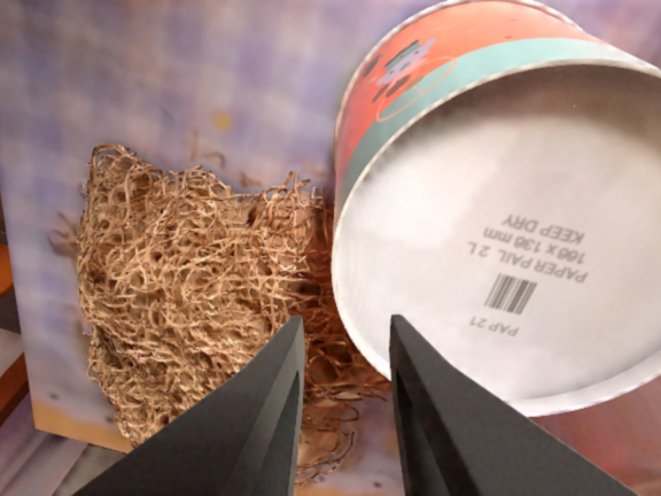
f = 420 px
Q1. What's the camera's distance to the paper bucket at <599, 256> in cm?
A1. 13.4

Q2. what depth is pixel <100, 152> at
Give it in cm.
A2. 27.9

Q3. Pixel <554, 91>: more than 5.5 centimetres from the lens or not?
A3. Yes.

